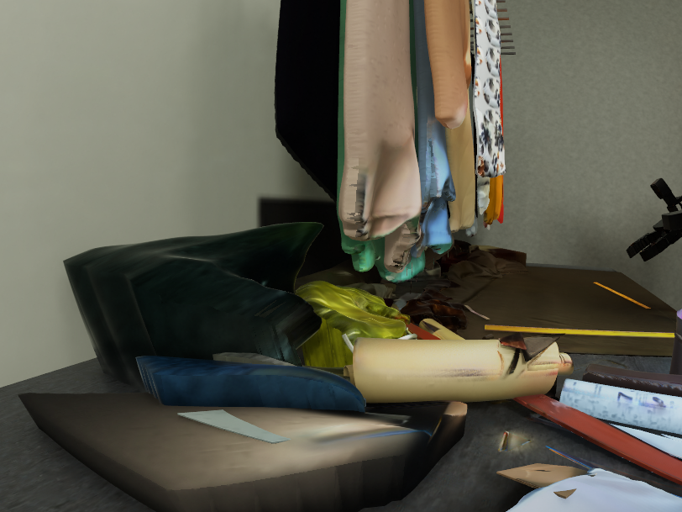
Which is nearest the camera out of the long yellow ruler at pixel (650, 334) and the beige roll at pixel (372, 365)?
Should be the beige roll.
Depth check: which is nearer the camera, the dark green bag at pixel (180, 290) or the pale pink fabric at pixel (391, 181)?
The dark green bag.
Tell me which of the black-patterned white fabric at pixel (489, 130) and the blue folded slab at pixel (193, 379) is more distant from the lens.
The black-patterned white fabric is the more distant one.
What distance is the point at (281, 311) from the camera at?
It's roughly 39.6 cm from the lens.
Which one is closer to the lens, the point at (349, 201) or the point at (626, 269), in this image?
That would be the point at (349, 201).
